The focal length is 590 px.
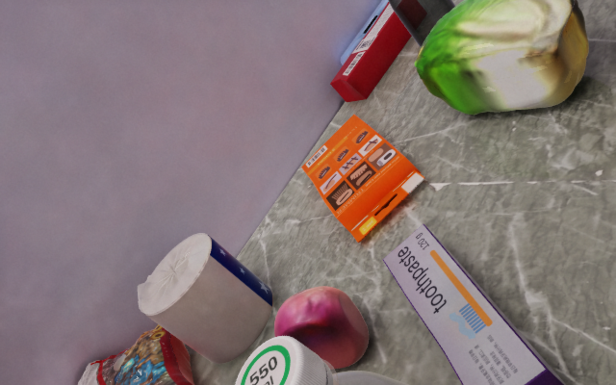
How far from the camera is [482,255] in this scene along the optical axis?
0.494 meters

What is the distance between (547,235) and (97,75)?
53.3 centimetres

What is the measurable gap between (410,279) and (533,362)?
0.135 m

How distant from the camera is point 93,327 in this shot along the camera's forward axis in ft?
2.298

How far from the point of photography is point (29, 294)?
0.660 meters

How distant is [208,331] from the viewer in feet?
1.991

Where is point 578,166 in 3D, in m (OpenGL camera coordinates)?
(0.227, 0.022, -0.490)

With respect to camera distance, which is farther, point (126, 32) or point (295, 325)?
point (126, 32)

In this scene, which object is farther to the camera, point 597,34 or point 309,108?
point 309,108

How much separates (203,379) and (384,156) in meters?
0.320

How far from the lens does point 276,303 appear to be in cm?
65.2

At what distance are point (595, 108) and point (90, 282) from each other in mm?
575

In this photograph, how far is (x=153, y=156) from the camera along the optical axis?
743 millimetres

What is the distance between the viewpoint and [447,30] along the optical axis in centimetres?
58.7

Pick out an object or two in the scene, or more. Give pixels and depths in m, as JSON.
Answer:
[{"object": "long red box", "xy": [361, 78], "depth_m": 0.845}, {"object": "orange box", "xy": [346, 188], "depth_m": 0.665}, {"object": "toilet paper roll", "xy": [183, 295], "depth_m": 0.583}, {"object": "green leafy vegetable", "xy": [511, 60], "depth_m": 0.522}]

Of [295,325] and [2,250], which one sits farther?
[2,250]

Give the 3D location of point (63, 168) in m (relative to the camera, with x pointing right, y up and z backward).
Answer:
(-0.285, 0.027, -0.681)

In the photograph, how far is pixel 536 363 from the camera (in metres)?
0.351
